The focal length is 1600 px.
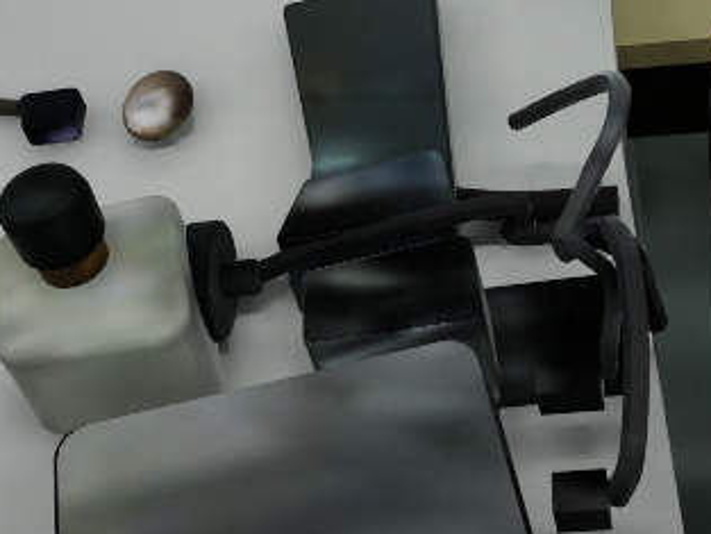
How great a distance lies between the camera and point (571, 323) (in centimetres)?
55.9

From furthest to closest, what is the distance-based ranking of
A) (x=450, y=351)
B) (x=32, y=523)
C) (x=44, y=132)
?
1. (x=44, y=132)
2. (x=32, y=523)
3. (x=450, y=351)

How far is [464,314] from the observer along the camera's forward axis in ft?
1.709

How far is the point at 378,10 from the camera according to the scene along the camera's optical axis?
0.691 meters

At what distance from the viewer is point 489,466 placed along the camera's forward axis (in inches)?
18.92

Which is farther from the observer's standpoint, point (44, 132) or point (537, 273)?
point (44, 132)

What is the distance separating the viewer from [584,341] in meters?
0.553

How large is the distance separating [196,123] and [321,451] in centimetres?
24.1

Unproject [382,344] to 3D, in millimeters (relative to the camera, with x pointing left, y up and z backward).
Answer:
(-9, -26, -529)

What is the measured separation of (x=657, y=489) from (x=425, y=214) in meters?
0.135

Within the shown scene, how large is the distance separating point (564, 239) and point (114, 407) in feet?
0.621

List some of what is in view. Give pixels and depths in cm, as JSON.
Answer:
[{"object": "shiny brown disc", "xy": [173, 94], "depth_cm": 68.9}, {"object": "dark bent slab", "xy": [360, 67], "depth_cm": 66.9}, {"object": "off-white rounded cube", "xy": [69, 307], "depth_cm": 57.1}, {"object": "black plug", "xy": [46, 110], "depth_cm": 70.4}]

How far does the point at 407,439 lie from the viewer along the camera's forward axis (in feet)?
1.620

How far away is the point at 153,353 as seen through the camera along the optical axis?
55.8 centimetres

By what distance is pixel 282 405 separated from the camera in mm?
513

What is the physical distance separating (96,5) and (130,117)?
10.8cm

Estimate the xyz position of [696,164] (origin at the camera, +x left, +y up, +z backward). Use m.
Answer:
(-0.345, 0.104, -1.610)
